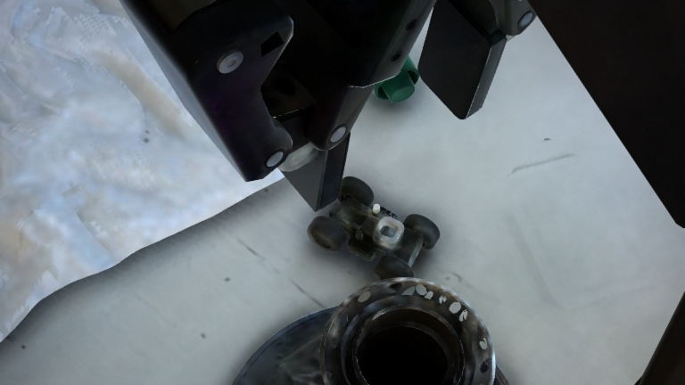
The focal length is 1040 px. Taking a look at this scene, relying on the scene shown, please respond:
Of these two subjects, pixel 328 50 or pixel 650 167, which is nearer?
pixel 650 167

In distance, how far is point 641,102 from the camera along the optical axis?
0.104 m

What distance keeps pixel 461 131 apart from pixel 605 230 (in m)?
0.061

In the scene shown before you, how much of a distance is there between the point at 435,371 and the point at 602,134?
0.503 feet

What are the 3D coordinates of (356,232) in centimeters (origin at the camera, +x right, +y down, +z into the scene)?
(0.4, 1.3, 33.5)

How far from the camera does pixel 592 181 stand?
368 millimetres

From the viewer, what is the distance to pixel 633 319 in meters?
0.344

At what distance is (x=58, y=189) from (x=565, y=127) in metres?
0.179

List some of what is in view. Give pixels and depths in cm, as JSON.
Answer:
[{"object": "tiny black buggy", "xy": [383, 240], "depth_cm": 33.4}]

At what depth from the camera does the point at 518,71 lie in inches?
15.32

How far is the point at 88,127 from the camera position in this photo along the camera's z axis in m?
0.354

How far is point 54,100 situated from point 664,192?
28.1 cm

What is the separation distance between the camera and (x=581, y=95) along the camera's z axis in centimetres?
38.6

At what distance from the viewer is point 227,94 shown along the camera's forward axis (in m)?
0.197

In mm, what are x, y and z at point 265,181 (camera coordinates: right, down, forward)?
(-26, -4, 348)

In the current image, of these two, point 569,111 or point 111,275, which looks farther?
point 569,111

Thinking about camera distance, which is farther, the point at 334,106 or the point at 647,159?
the point at 334,106

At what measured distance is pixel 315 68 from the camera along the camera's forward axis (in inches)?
9.14
